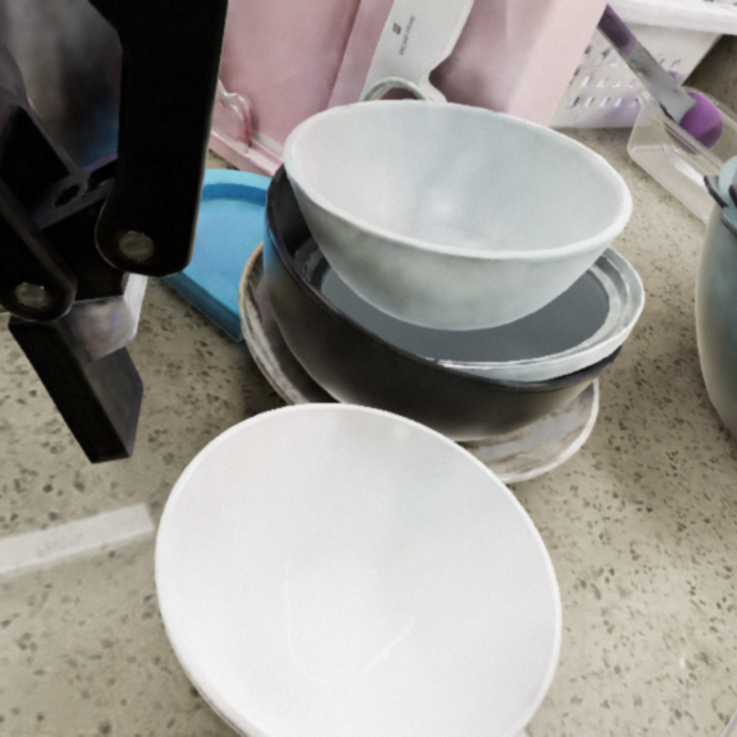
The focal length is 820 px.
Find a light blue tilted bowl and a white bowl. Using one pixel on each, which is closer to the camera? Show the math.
Light blue tilted bowl: at (513, 227), depth ≈ 40.8 cm
White bowl: at (320, 532), depth ≈ 29.7 cm
Compare the depths: 29.7 < 40.8
Closer: white bowl
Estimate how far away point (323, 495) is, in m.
0.295
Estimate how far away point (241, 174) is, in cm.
44.9
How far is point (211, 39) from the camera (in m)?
0.102
